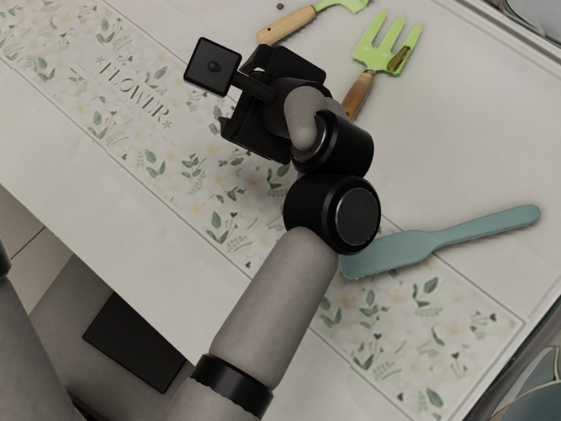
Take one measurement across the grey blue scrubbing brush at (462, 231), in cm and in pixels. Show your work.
True size ~ 22.6 cm
Edge pixels: (340, 266), (540, 210)
Size in pixels = sqrt((540 - 340)**2 + (266 - 210)**2) = 208 px
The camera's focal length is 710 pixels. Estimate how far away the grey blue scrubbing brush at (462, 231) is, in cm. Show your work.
Depth = focal length * true size / size in pixels = 710 * 22.6 / 208 = 77.1 cm
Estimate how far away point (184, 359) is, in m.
1.319
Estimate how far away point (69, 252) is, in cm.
164.3
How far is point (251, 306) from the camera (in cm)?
54.0
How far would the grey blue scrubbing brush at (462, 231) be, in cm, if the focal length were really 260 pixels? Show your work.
Depth = focal length * true size / size in pixels = 260 * 22.6 / 208 = 28.2 cm
